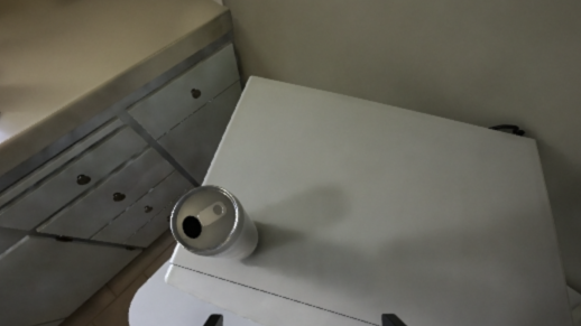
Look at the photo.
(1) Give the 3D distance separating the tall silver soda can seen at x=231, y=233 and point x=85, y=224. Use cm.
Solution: Around 92.9 centimetres.
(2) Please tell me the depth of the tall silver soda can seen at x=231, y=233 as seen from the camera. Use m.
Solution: Around 0.168 metres.
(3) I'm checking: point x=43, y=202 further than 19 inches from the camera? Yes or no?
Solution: Yes.
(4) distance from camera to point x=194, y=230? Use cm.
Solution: Around 17.1 centimetres.
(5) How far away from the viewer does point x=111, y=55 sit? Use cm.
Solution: Around 58.8 centimetres.
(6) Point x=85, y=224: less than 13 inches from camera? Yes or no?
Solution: No.
